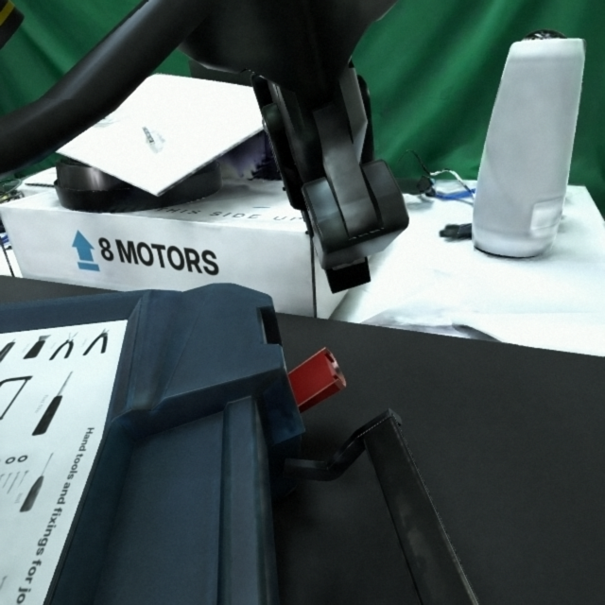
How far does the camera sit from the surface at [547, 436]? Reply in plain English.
Its depth is about 29.4 cm.
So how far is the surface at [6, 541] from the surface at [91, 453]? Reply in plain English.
Roughly 3.9 cm in a straight line.
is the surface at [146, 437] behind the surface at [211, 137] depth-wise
nope
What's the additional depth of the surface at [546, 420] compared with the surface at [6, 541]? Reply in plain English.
By about 16.2 cm.
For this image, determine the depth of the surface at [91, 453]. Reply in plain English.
Around 17.8 cm.
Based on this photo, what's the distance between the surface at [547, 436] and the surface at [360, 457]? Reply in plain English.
Around 12.2 cm, point to point.
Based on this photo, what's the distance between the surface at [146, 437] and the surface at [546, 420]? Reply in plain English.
Roughly 25.6 cm in a straight line.
